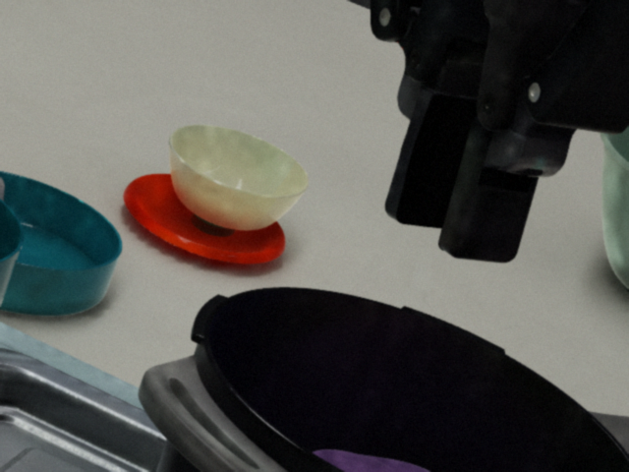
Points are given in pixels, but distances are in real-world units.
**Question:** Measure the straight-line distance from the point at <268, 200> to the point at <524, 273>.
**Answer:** Around 0.21 meters.

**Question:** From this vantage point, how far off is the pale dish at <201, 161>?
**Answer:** Around 1.41 meters.

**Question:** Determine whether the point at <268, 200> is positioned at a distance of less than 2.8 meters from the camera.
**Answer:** Yes.

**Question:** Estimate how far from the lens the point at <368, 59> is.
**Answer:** Around 1.77 meters.

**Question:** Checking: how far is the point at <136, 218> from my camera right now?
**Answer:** Around 1.35 meters.

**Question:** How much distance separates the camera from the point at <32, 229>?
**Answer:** Around 1.31 meters.

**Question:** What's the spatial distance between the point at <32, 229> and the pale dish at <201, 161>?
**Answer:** Around 0.14 meters.

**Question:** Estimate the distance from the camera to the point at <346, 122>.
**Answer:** Around 1.63 meters.

